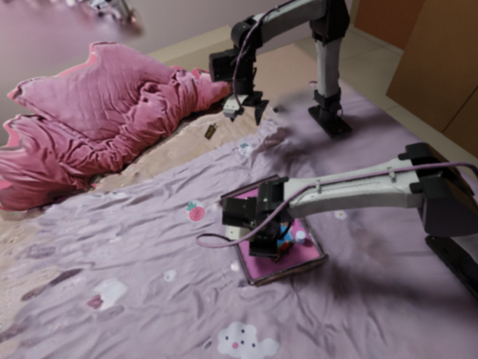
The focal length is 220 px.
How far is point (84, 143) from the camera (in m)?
1.022
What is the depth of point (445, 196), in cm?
25.5
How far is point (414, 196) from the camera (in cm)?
28.7
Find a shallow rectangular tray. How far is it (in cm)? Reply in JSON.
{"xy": [322, 250], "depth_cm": 61.2}
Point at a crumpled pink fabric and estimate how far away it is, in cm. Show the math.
Pixel: (49, 148)
Edge pixels: (55, 75), (120, 168)
Size in pixels = √((120 − 55)² + (168 − 75)²) = 113 px
Actual size ≈ 50.3 cm
Depth = focal length × actual size / size in pixels = 220 × 50.3 / 113 = 97.9 cm
